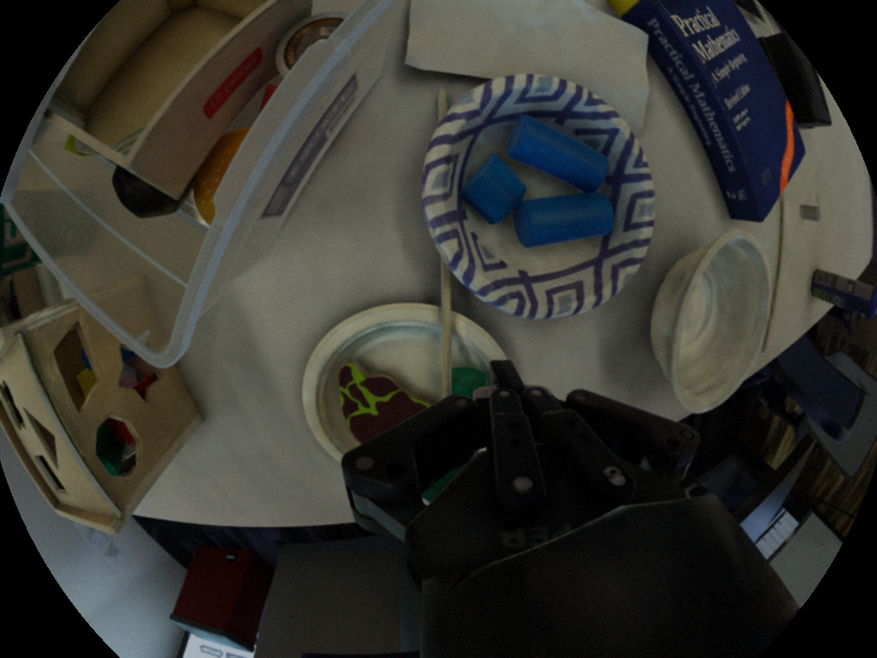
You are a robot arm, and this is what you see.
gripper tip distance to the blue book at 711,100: 11 inches
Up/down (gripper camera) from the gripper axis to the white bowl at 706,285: up
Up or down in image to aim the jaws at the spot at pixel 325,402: down
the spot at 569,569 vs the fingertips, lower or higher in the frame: lower
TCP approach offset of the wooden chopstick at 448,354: 1 inch
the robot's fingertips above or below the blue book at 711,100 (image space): below
